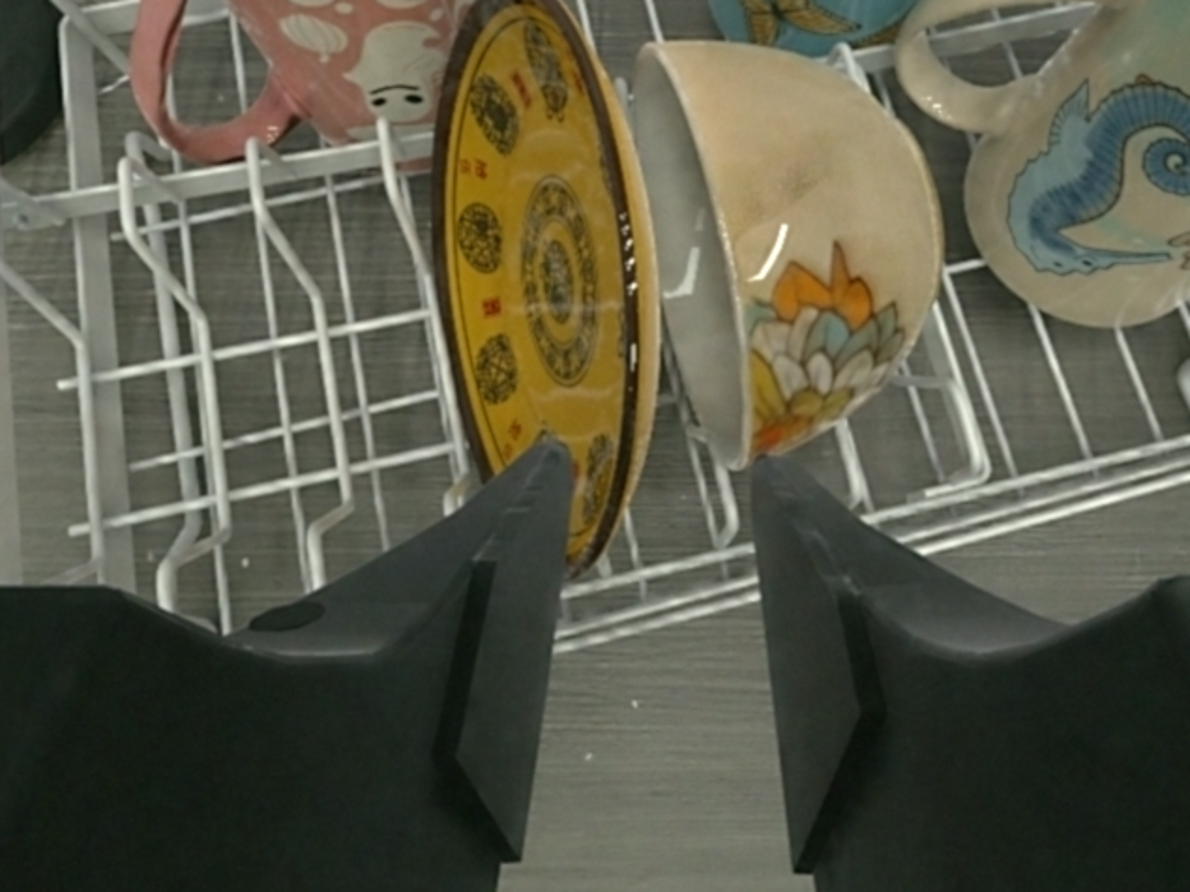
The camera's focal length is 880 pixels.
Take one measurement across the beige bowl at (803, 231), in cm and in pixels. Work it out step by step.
Actual span: about 9.3 cm
Edges: (768, 47), (826, 428)
Span in the image = sqrt((826 - 768)^2 + (428 - 47)^2) = 385 px
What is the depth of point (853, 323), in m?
0.200
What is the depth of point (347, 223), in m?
0.363
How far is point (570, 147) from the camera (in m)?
0.215
